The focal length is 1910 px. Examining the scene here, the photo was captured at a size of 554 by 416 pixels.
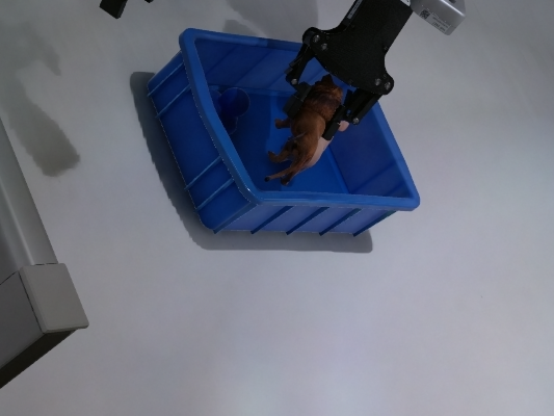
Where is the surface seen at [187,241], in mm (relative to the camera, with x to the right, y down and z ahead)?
(-77, 29, 1651)

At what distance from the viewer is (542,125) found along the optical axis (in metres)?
2.205

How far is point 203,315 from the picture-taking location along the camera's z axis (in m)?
1.614

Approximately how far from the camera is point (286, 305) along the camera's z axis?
1699 millimetres

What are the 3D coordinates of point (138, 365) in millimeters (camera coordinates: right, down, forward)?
(-111, 126, 1527)

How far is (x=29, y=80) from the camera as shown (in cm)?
162.0

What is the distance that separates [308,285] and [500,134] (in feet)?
1.554

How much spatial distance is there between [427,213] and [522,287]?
13.7 centimetres

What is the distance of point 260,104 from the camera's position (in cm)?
183.1

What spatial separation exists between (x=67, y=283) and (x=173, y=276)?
0.654 m

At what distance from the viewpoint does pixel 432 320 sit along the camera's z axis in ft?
6.048

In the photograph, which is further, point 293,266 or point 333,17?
point 333,17

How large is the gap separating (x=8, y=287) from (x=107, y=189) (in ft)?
2.185

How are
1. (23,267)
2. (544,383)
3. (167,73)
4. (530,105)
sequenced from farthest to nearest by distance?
(530,105) → (544,383) → (167,73) → (23,267)

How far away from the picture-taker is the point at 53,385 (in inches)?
57.10

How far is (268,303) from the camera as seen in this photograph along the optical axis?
66.28 inches

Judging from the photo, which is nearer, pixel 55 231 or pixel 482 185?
pixel 55 231
